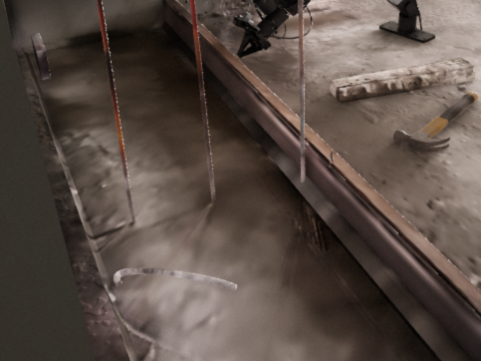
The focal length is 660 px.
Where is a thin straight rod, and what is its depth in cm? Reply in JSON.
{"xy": [301, 49], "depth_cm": 141.0}
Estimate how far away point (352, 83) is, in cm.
193.9
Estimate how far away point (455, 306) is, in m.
1.111
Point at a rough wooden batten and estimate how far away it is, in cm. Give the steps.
Pixel: (379, 87)
Endpoints: (330, 92), (473, 67)
Size in the image = √((473 - 330)² + (92 - 67)²) = 145 px
True size ≈ 44.4 cm
Distance = focal length · true size / size in the image = 660 · 44.4 / 145 = 202.1 cm
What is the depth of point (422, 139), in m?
1.670
